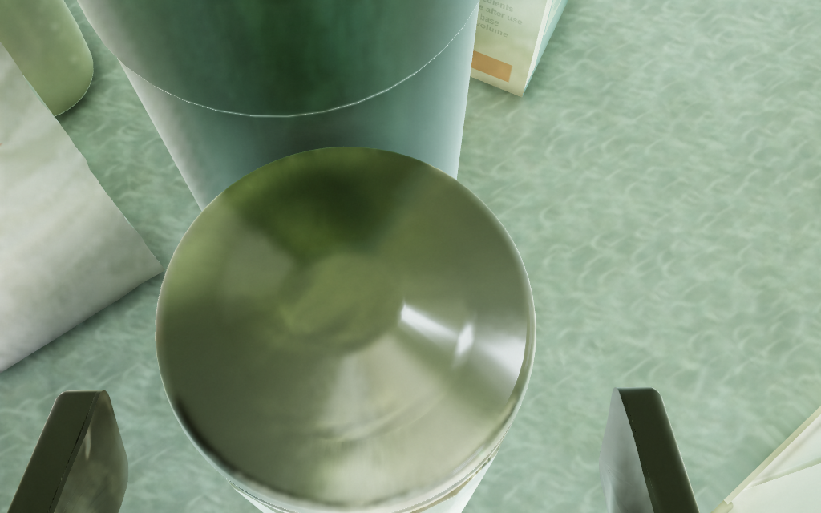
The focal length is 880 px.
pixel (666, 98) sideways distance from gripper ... Right: 103 millimetres
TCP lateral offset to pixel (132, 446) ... Left: 80 millimetres
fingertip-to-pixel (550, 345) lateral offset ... Right: 54 millimetres
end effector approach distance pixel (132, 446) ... 76 millimetres
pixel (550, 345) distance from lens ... 289 millimetres
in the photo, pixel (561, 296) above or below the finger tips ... Above
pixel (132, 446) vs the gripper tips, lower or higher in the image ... Lower
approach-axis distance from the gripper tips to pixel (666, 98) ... 185 millimetres
